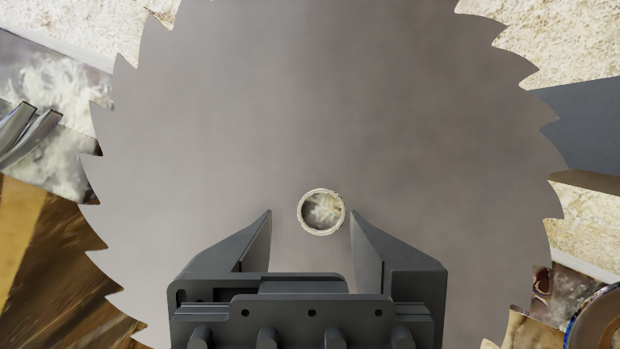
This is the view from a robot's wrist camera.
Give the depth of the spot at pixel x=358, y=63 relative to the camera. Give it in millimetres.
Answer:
190
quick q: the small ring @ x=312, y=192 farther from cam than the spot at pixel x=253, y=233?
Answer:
Yes
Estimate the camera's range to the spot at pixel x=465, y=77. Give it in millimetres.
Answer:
191
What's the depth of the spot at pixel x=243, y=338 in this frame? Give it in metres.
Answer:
0.098
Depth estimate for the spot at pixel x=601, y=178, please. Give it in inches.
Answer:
17.5
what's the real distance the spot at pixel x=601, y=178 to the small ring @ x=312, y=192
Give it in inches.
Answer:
18.4
